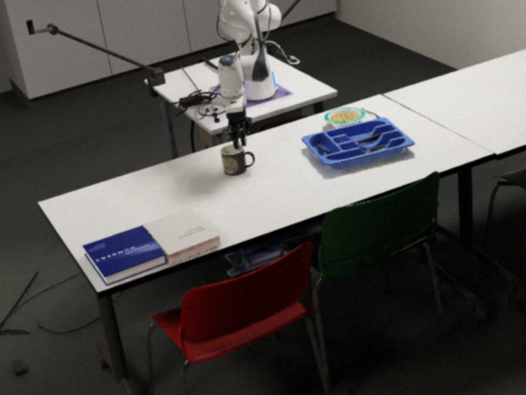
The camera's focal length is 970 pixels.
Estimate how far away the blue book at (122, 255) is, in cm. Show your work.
Physical size ≈ 21.7 cm
Edge pixels: (92, 266), (156, 243)
Apparent size = √((156 - 92)² + (266 - 243)²) = 68 px
Depth = focal length · physical size / apparent size = 970 · 21.7 / 68 = 309.5 cm
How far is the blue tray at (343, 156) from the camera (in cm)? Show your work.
Physical size ≈ 35.5 cm
Edge pixels: (314, 155), (403, 133)
Apparent size = √((403 - 314)² + (155 - 133)²) = 92 px
Depth = focal length · physical size / apparent size = 970 · 35.5 / 92 = 374.3 cm
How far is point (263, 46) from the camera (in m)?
3.547
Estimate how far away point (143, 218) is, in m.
3.411
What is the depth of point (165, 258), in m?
3.105
